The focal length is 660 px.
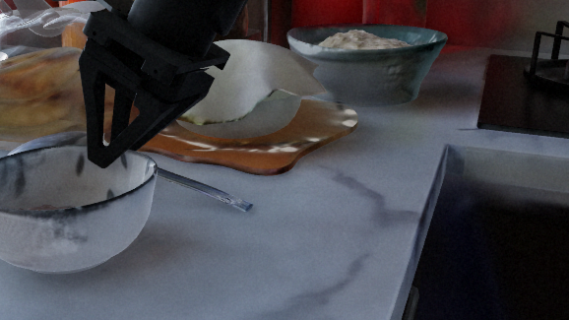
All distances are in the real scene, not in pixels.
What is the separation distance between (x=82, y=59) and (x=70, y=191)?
0.332 feet

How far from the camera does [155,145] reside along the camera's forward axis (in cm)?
61.9

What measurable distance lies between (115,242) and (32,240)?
47mm

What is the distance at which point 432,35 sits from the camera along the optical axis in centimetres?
83.1

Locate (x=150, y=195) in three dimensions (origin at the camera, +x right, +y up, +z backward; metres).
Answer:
(-0.084, -0.022, -0.422)

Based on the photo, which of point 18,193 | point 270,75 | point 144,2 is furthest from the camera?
point 270,75

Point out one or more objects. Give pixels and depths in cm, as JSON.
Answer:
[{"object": "white leaf patterned bowl", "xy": [123, 200], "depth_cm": 39.2}, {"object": "metal ladle", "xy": [182, 180], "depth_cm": 51.3}]

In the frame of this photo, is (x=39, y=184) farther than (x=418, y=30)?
No

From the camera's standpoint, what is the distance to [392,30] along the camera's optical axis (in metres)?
0.881

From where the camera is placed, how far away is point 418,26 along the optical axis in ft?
3.476

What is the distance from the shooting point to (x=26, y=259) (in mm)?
386

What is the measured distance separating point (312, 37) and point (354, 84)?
13.9 cm

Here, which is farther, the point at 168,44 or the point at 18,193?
the point at 18,193

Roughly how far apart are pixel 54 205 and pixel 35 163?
0.031m

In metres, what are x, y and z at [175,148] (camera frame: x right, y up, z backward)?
(-0.100, 0.011, -0.612)

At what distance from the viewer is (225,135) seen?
2.034 ft

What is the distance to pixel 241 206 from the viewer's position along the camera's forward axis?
19.78 inches

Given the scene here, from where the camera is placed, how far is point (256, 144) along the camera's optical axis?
2.060ft
